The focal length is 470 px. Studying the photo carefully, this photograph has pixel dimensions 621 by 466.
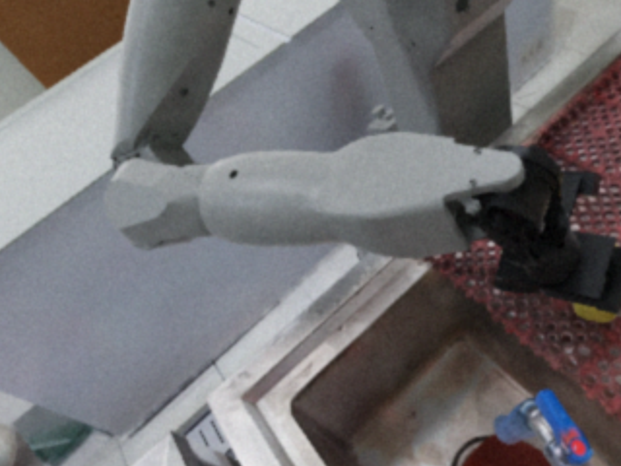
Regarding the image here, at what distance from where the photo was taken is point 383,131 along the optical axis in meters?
1.176

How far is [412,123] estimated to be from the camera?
0.906 m

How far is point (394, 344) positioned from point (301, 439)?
0.217 meters

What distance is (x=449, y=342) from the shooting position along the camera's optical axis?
88.5 cm

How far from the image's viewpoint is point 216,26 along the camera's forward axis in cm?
53.8

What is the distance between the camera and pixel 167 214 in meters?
0.540

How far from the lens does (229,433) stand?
0.664 metres

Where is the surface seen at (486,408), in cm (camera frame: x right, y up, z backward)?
(31.4, -29.9, -80.7)

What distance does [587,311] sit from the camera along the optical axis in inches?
21.30

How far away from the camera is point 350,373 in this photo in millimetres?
735

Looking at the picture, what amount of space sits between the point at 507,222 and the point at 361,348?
1.335 ft

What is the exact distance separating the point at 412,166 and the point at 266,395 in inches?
17.38

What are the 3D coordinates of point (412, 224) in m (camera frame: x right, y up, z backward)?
(0.090, 0.009, -0.387)

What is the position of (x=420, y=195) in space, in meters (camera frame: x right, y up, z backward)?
(0.093, 0.032, -0.373)

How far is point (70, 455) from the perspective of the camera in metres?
1.687
